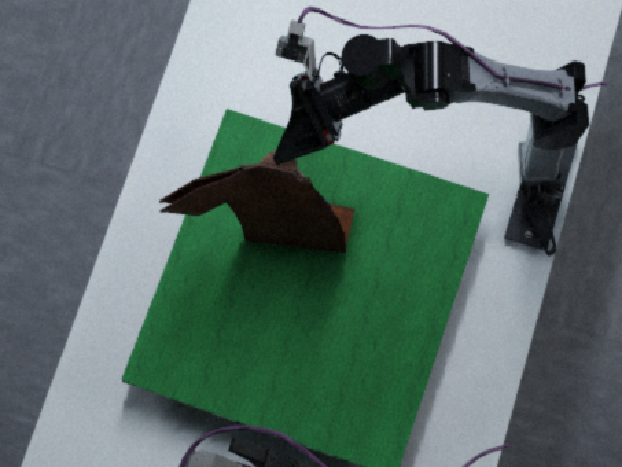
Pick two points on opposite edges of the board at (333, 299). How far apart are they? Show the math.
Real size ≈ 45.5 cm
Edge pixels: (173, 246), (442, 336)
Apparent size = √((442 − 173)² + (336 − 246)²) = 284 px
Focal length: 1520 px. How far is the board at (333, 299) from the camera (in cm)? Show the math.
Distance from the camera = focal length × real size / apparent size = 1520 × 45.5 / 284 = 243.5 cm
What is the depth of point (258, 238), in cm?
245.1
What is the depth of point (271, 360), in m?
2.40
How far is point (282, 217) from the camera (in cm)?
235.5
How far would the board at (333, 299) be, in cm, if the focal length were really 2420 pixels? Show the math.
Distance from the camera = focal length × real size / apparent size = 2420 × 45.5 / 284 = 387.7 cm
